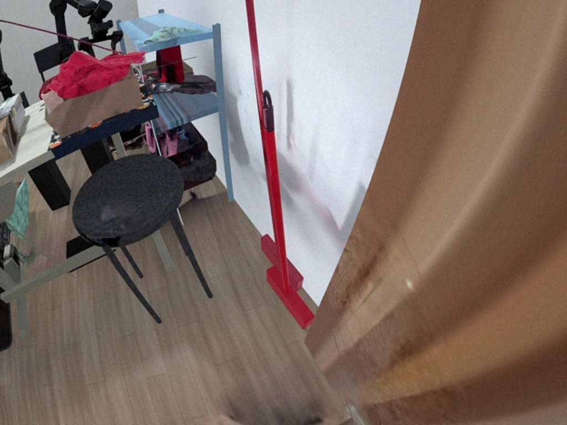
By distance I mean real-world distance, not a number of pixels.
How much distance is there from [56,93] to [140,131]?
0.938 metres

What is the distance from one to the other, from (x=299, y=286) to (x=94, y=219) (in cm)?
82.8

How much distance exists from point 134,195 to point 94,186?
16.7cm

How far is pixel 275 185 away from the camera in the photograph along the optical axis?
2.217ft

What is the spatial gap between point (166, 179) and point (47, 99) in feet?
1.400

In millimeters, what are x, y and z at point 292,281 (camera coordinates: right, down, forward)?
(38, 284, 1137)

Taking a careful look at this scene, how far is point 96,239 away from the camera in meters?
0.602

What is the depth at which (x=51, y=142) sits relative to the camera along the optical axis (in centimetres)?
59.2

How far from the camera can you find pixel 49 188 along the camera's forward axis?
1284 millimetres

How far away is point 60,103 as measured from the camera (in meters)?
0.555

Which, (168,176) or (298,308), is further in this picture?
(298,308)

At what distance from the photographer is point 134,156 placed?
81.7cm

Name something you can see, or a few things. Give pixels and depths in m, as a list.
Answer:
- navy patterned cloth (124, 121): 0.677 m
- red pole (285, 294): 1.073 m
- round stool (149, 201): 0.690 m

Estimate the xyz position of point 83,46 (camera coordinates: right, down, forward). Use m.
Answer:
(-0.759, -0.629, 0.748)

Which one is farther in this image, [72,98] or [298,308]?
[298,308]

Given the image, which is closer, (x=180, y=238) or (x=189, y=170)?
(x=180, y=238)

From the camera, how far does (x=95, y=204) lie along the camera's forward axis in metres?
0.674

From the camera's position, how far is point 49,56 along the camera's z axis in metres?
1.439
